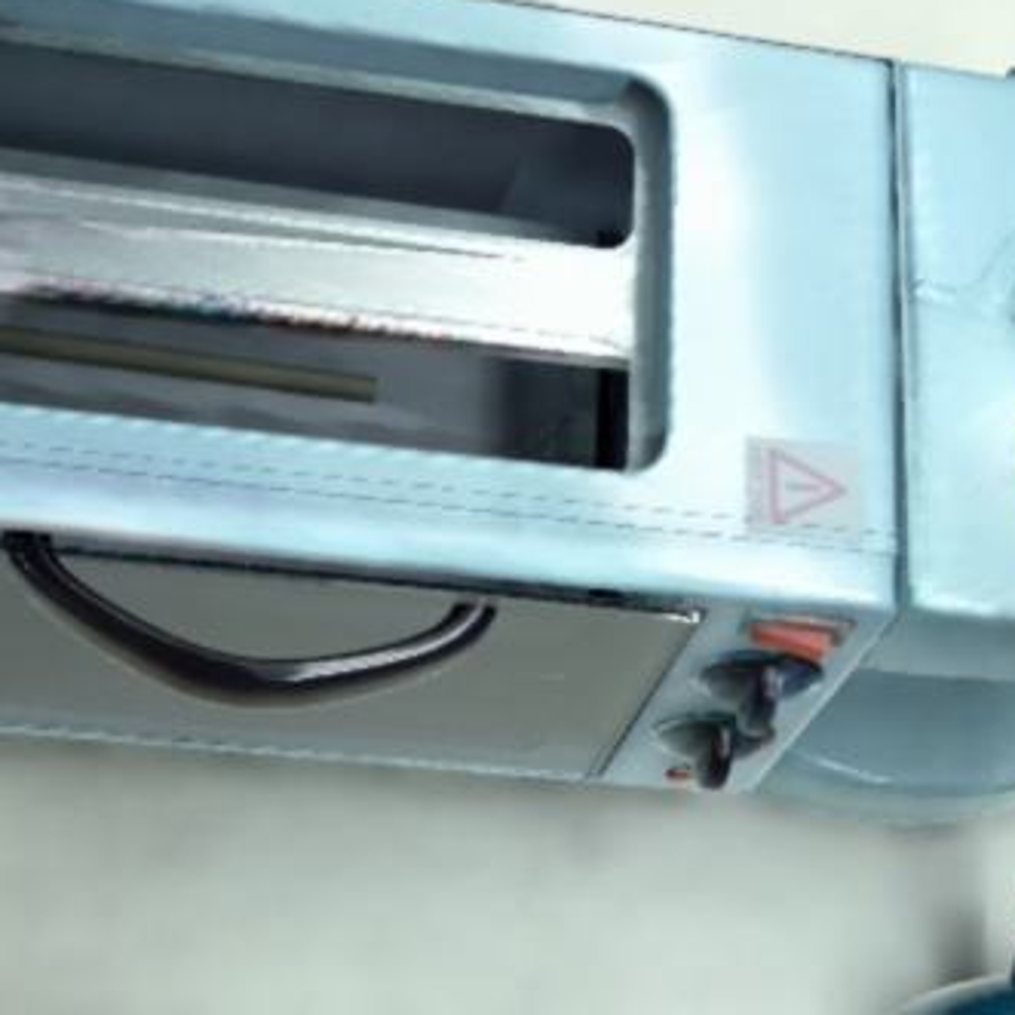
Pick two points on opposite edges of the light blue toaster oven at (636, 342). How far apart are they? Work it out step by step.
True size: about 23.9 cm
Opposite edges: (591, 781), (669, 24)
Size in the image = sqrt((669 - 591)^2 + (781 - 24)^2) = 761 px
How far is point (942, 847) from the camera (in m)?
0.959
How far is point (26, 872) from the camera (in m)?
0.875
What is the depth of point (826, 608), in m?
0.765
